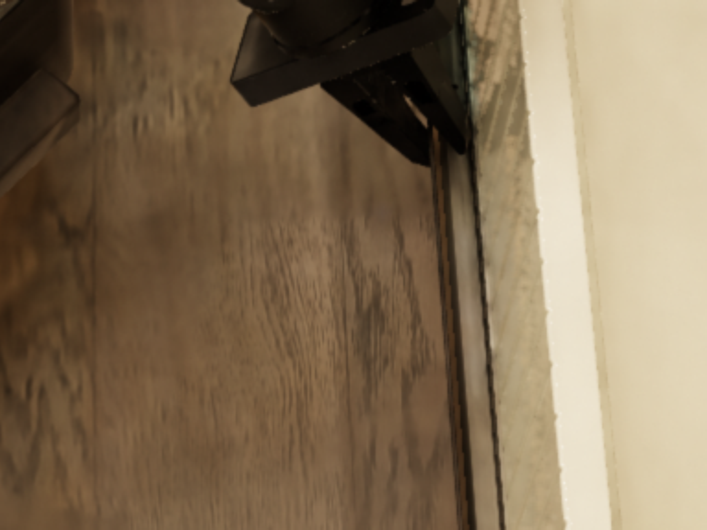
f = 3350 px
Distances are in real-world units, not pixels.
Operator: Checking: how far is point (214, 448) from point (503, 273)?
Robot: 0.35 meters
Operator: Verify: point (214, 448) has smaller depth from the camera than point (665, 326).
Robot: No
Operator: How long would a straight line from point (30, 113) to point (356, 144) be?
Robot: 0.25 meters
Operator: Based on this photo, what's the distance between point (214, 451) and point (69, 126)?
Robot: 0.20 meters
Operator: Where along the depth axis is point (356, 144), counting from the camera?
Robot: 1.78 meters
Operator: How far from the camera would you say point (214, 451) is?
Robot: 1.70 meters
